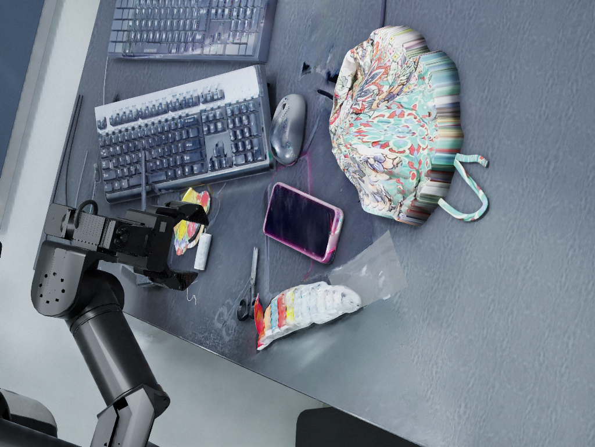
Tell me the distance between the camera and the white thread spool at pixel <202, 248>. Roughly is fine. around 12ft
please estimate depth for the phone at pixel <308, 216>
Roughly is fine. around 12ft
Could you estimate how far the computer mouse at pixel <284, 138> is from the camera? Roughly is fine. around 12ft
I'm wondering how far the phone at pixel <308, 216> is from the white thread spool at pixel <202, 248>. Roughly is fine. around 1ft
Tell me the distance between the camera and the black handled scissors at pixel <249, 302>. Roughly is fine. around 12ft
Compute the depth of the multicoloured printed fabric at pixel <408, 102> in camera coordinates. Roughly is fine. around 11ft
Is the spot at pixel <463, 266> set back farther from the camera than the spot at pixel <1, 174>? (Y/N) N
